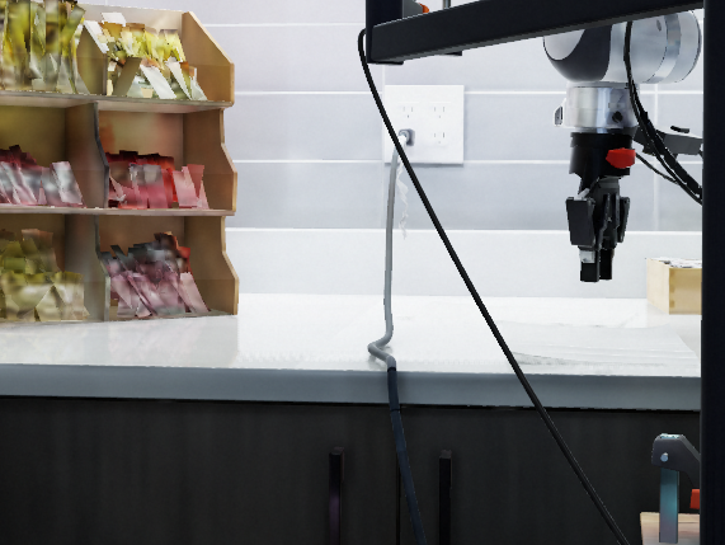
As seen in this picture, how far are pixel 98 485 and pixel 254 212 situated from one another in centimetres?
78.6

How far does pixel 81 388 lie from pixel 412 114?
2.760 ft

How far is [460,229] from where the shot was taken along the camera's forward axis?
195.3 centimetres

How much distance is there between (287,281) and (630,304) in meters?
0.513

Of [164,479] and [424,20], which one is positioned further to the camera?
[164,479]

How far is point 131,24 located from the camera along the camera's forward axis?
1670 mm

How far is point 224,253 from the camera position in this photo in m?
1.693

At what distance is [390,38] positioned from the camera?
103.7 centimetres

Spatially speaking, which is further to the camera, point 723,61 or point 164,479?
point 164,479

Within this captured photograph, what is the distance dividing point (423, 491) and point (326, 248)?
786mm

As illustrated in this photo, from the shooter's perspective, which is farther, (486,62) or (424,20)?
(486,62)

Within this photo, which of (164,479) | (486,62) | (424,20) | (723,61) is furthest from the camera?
(486,62)

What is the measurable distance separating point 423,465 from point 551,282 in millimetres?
754

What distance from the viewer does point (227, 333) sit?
1.489 meters

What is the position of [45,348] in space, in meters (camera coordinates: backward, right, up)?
(-1.360, -0.325, -0.077)

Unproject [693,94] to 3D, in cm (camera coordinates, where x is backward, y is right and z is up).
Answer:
(-188.9, 48.7, 26.1)

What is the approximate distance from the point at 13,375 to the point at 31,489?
0.113m

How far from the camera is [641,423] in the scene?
3.920 ft

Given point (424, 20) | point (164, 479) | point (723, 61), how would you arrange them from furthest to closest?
point (164, 479), point (424, 20), point (723, 61)

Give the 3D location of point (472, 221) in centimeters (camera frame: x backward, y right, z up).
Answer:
(-195.0, 16.5, 7.6)

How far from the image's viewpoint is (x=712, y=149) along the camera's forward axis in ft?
2.188

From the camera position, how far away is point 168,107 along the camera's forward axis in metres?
1.669

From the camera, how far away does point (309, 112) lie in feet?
6.461
